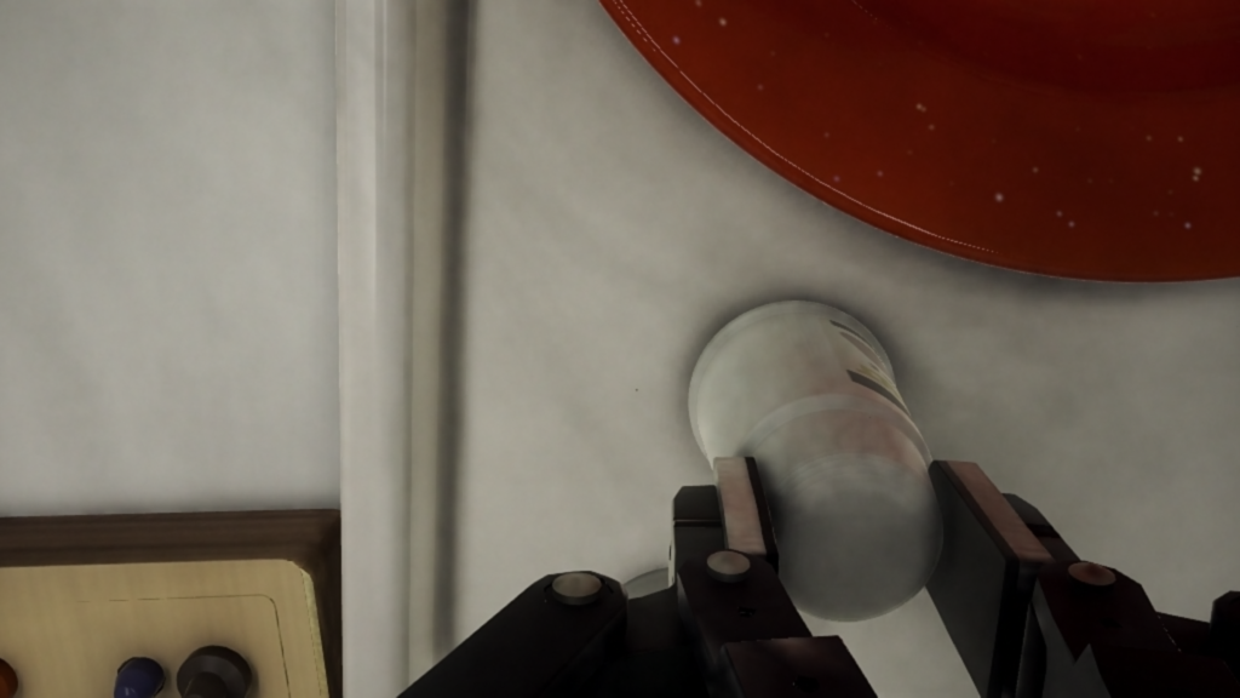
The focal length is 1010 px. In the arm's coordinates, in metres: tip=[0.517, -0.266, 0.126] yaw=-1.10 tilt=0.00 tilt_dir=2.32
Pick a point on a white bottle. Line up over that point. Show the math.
White bottle: pixel (745, 362)
Going straight down, the gripper lands at: (791, 405)
Error right in the picture ≈ -0.013 m
Error up in the picture ≈ 0.017 m
Picture right, in the arm's axes = (cos(yaw), sin(yaw)) = (cos(-1.10), sin(-1.10)) = (0.454, -0.891)
Picture up, in the arm's axes = (-sin(yaw), cos(yaw)) = (0.891, 0.454)
Move = error right × picture right + error up × picture up = -0.013 × (0.454, -0.891) + 0.017 × (0.891, 0.454) = (0.009, 0.019) m
New position = tip + move = (0.517, -0.266) + (0.009, 0.019) = (0.526, -0.247) m
Length of the move = √(0.009² + 0.019²) = 0.021 m
Lined up to begin with (within 0.02 m)? 0.021 ≥ 0.02, so no
